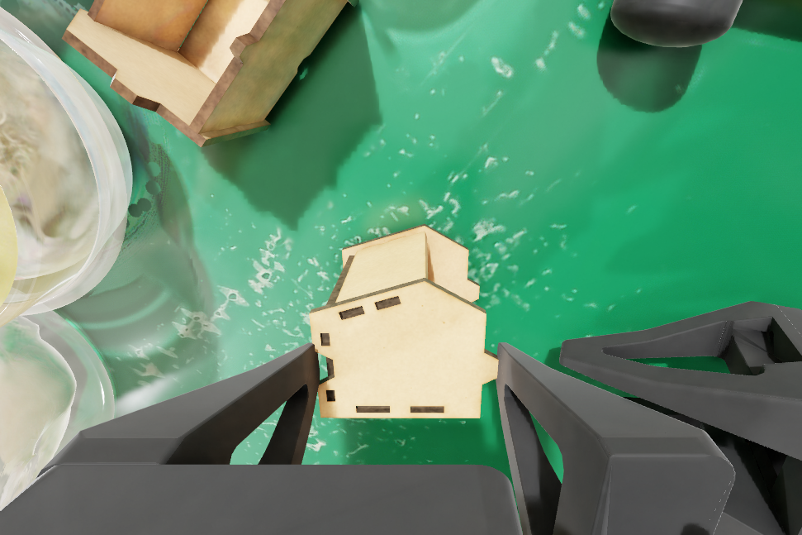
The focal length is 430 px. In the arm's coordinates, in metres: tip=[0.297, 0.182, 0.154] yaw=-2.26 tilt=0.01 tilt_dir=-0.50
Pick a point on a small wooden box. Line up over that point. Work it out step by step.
Small wooden box: pixel (287, 20)
Spot straight below the gripper: (411, 289)
Error right in the picture ≈ -0.032 m
Error up in the picture ≈ 0.100 m
Picture right, in the arm's axes = (cos(yaw), sin(yaw)) = (cos(-2.26), sin(-2.26)) = (-0.636, -0.772)
Picture up, in the arm's axes = (-sin(yaw), cos(yaw)) = (0.772, -0.636)
Move = error right × picture right + error up × picture up = -0.032 × (-0.636, -0.772) + 0.100 × (0.772, -0.636) = (0.098, -0.039) m
New position = tip + move = (0.297, 0.182) + (0.098, -0.039) = (0.395, 0.143) m
Distance to move = √(0.098² + (-0.039)²) = 0.105 m
Already lined up (within 0.02 m)? 0.105 ≥ 0.02, so no
